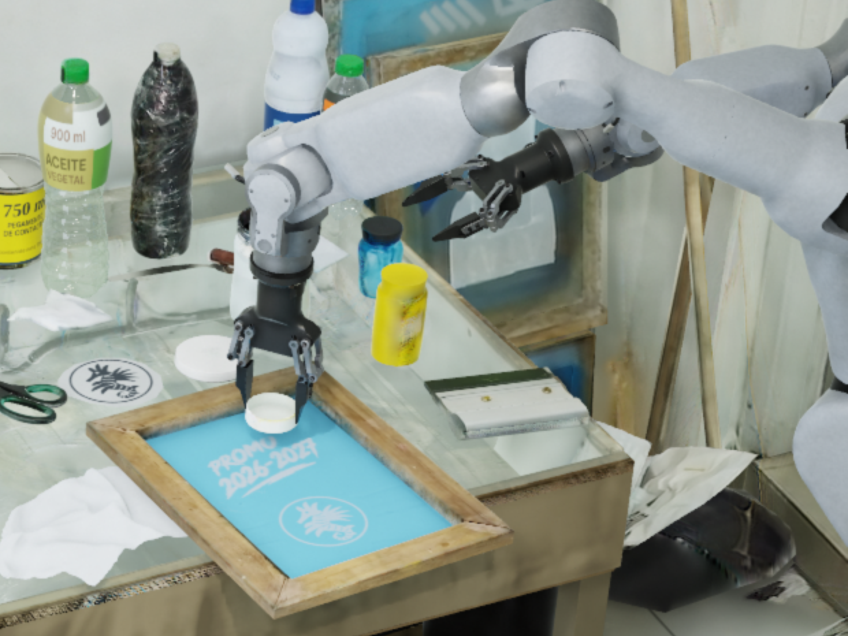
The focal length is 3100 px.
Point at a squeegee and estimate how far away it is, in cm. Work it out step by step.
Location: (542, 397)
Opposite edges: (441, 410), (571, 396)
Span in pixels = √((571 - 441)² + (410 - 396)²) = 131 px
Physical span ≈ 15.5 cm
Depth = focal length · physical span / span in pixels = 3100 · 15.5 / 131 = 366.8 cm
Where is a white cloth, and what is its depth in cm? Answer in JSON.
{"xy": [47, 527], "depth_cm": 323.4}
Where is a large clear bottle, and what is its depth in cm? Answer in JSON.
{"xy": [64, 231], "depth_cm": 360.4}
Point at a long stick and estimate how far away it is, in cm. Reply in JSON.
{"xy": [690, 178], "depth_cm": 429.6}
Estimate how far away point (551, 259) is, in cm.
433.6
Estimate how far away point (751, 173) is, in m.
3.08
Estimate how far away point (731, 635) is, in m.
4.53
